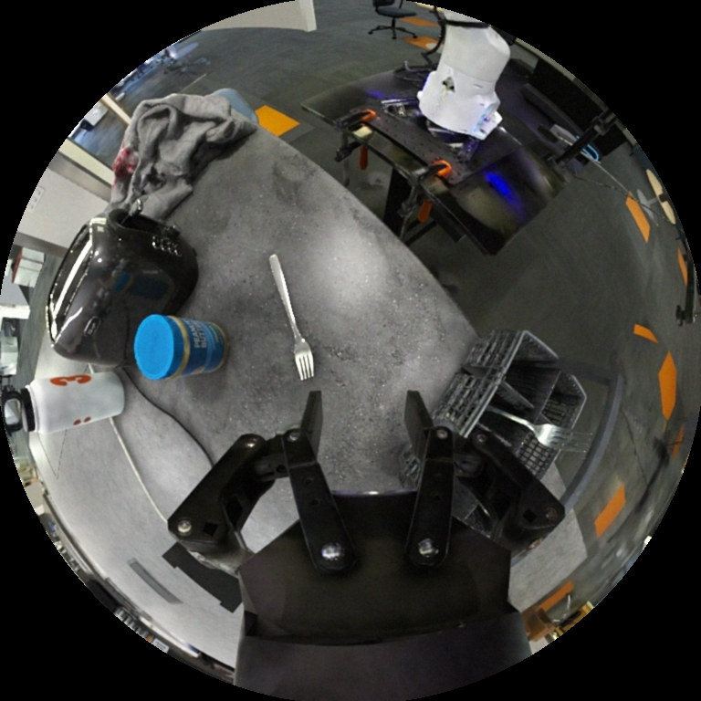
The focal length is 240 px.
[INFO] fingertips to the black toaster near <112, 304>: 324 mm.
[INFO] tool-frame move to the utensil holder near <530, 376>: 221 mm right; 39 mm down; 95 mm forward.
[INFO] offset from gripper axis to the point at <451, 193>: 184 mm right; 225 mm up.
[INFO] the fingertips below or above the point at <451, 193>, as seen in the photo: Below.
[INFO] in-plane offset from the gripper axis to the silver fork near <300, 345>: 75 mm left; 30 mm down.
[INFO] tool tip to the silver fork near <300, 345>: 196 mm.
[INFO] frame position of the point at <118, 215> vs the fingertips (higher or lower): Higher.
